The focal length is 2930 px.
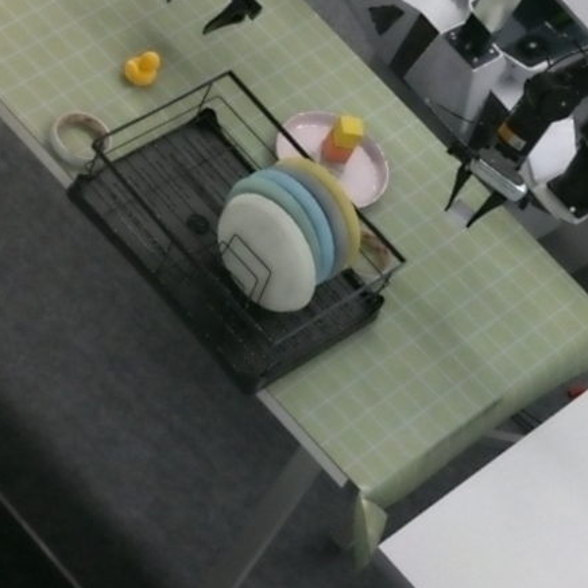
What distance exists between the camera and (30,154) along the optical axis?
522.5 centimetres

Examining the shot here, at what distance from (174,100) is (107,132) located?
4.96 inches

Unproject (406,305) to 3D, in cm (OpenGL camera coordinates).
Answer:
(16.8, -1.7, -436.1)

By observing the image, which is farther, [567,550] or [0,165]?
[0,165]

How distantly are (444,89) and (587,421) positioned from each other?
70.0 cm

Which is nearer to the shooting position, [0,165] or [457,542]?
[457,542]

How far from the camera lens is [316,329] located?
4251mm

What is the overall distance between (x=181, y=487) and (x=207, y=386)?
0.23 metres

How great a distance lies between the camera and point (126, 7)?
14.782ft

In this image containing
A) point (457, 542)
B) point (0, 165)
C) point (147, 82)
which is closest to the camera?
point (457, 542)

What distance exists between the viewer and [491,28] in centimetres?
464.8

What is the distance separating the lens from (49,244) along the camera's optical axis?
5.12 meters

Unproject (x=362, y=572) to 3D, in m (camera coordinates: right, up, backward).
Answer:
(0.115, -0.471, -4.955)

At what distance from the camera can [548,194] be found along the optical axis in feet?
15.01

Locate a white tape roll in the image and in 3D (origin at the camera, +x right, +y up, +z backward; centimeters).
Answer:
(70, 157), at (-32.5, 19.9, -426.8)

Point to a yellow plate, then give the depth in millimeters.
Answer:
(351, 216), 4184 millimeters

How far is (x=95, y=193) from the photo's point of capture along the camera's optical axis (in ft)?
13.93

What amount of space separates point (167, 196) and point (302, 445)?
0.41m

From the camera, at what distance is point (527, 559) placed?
4155 mm

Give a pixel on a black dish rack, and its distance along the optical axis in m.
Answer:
[147,198], 4.278 m
